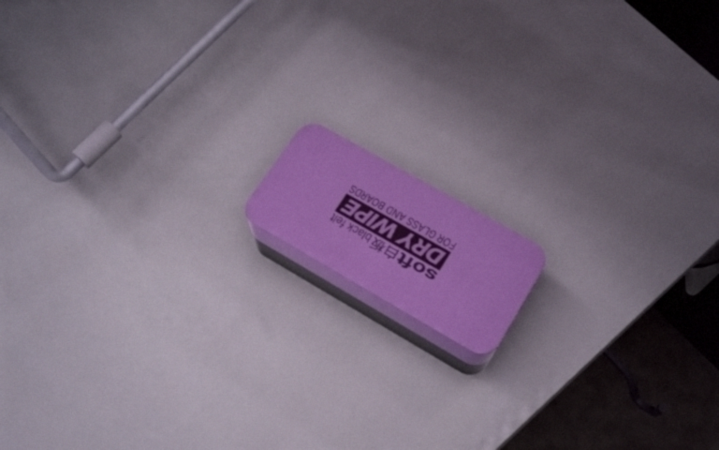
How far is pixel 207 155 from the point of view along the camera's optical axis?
1.337 feet

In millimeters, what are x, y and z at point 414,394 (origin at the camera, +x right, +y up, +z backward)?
(21, -64, -368)

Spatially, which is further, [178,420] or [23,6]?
[23,6]

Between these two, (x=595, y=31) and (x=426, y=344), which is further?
(x=595, y=31)

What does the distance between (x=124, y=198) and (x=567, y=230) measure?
18.1 centimetres

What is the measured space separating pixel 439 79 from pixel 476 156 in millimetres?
40

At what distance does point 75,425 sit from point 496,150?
0.199 m

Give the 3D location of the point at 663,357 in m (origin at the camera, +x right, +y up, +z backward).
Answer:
(0.317, -0.138, -1.015)

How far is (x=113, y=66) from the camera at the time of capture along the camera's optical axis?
1.394 feet

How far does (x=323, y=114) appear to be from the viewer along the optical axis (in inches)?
16.30

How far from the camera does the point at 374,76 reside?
42.1cm

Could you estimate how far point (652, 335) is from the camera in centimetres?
102.5

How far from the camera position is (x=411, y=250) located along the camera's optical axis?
356 millimetres

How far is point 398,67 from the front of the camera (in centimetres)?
42.2

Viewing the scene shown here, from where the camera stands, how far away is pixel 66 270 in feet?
1.276

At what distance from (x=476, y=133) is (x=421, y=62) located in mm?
41

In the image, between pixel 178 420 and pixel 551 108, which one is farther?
pixel 551 108
